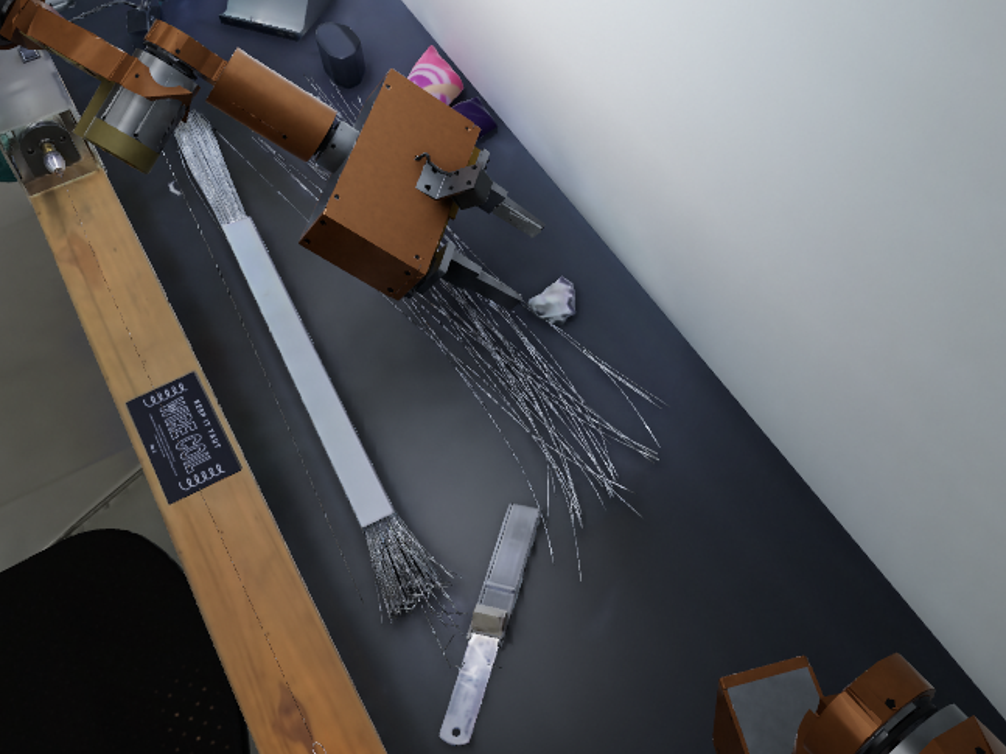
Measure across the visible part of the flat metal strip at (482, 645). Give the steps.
True size ≈ 17.1 cm
Edge pixels: (453, 744), (524, 505)
Apparent size = sqrt((524 - 453)^2 + (744 - 505)^2) = 249 px
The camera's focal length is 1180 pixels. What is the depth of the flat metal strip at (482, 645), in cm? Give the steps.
Distance = focal length * true size / apparent size = 1180 * 17.1 / 249 = 81.0 cm
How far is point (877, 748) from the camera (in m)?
0.384
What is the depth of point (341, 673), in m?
0.715
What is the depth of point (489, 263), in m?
0.979
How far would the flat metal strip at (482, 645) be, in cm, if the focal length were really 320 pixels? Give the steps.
Distance = focal length * true size / apparent size = 320 * 17.1 / 249 = 22.0 cm
